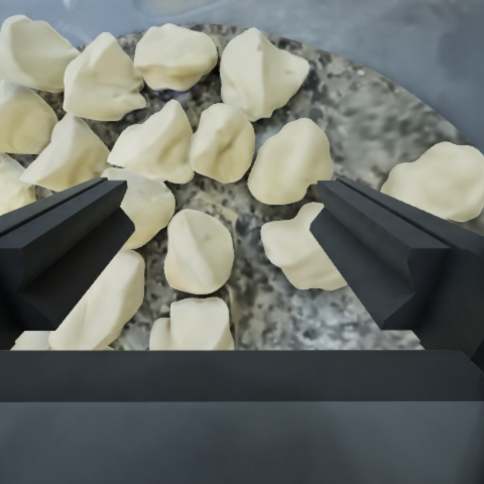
Quick one: depth of the surface at column 389, row 61? (Unit: centimetres) Say it as you would aloud. twenty centimetres
Gripper needs to face the surface at column 389, row 61. What's the shift across and up/down? (Unit: centimetres) Say it as you would aloud. right thirteen centimetres and up seven centimetres
how much to nudge the hand left or right for the surface at column 481, row 123
(Unit: centimetres) Say it as you would aloud. right twenty centimetres
